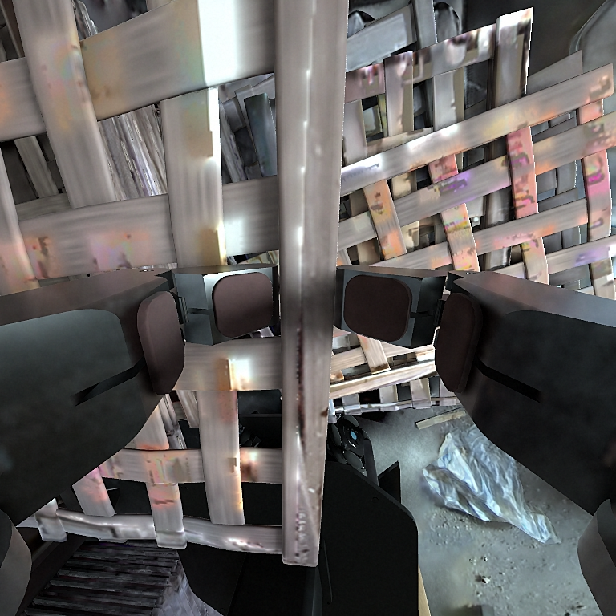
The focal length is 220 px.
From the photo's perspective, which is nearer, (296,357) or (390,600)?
(296,357)

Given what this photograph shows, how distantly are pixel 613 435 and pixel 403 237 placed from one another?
0.323m

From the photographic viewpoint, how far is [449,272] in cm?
9.3

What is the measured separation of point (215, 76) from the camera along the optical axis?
0.096 meters

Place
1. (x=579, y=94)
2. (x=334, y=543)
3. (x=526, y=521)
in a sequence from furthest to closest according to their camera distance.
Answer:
(x=526, y=521) → (x=334, y=543) → (x=579, y=94)

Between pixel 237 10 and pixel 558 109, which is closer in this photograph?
pixel 237 10

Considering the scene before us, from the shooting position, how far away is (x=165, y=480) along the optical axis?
175mm

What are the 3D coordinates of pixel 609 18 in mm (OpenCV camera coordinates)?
(405, -390, 291)

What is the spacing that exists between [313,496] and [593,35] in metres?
0.674

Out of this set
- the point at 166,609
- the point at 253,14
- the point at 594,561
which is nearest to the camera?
the point at 594,561

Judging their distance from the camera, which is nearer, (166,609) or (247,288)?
(247,288)

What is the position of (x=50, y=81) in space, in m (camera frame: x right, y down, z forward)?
(-0.125, -0.109, 0.105)

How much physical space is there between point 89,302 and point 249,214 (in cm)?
8.5

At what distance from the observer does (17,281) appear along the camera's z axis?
0.140 meters

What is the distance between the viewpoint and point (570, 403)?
0.042 m

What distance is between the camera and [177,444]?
30.6 cm

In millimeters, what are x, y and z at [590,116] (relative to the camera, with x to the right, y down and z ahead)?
(334, -226, 255)

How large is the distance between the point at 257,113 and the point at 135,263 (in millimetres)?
279

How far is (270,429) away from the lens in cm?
52.7

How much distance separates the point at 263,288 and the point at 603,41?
60.2cm

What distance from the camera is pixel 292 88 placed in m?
0.091

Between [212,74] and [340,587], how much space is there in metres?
0.777

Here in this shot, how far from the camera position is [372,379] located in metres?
0.374
